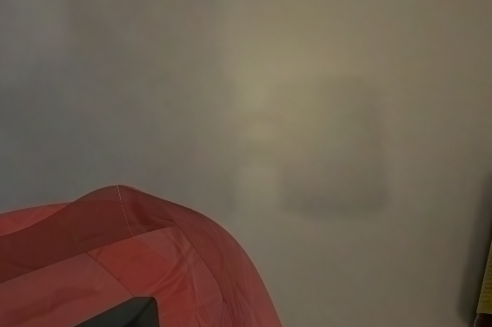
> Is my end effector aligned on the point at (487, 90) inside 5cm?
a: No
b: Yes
a
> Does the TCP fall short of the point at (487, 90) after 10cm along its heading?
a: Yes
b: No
a
